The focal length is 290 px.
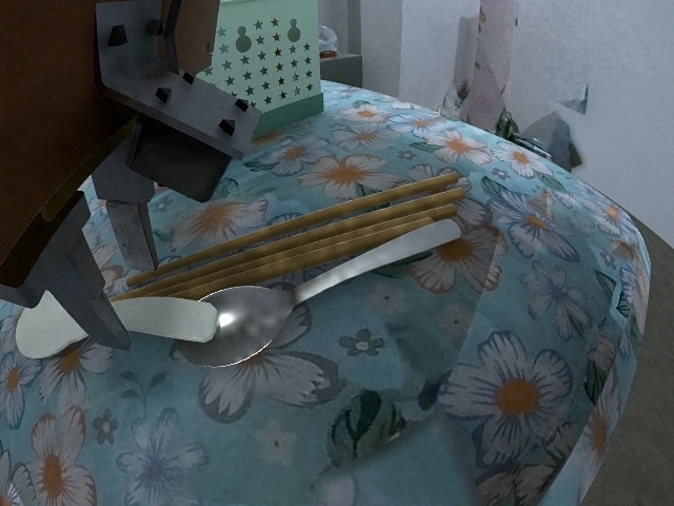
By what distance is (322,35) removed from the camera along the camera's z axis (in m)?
1.142

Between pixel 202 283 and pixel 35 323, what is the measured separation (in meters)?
0.139

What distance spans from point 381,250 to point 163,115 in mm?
119

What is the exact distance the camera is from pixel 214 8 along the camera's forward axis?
0.278 ft

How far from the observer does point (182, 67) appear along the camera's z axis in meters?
0.078

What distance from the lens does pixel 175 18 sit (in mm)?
47

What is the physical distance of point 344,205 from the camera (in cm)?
18.4

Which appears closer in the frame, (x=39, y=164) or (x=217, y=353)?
(x=39, y=164)

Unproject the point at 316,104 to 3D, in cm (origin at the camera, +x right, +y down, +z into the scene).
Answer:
(-2.4, -17.3, 31.2)

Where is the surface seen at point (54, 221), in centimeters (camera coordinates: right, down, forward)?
(-5.6, -0.6, 3.9)

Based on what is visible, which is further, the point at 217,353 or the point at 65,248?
the point at 217,353

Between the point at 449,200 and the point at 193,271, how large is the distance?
17.0cm

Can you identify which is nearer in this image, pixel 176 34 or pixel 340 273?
pixel 176 34

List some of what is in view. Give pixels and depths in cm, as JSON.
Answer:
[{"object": "large white spoon", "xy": [155, 317], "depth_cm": 11.1}, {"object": "steel spoon", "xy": [259, 307], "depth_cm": 13.5}]

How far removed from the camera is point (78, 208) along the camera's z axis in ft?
0.146

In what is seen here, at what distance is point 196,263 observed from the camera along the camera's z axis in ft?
0.530

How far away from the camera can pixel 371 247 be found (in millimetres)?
162

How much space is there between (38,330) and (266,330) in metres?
0.165
